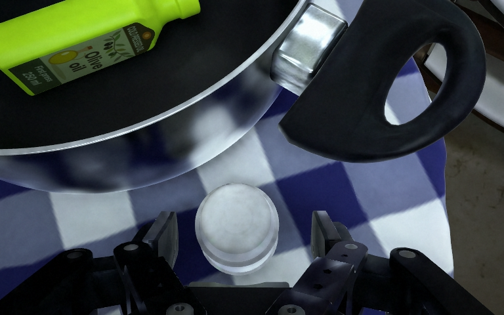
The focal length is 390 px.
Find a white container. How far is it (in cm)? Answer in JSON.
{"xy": [237, 243], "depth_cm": 15.6}
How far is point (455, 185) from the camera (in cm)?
100.5
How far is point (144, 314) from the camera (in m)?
0.097
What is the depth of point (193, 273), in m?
0.220
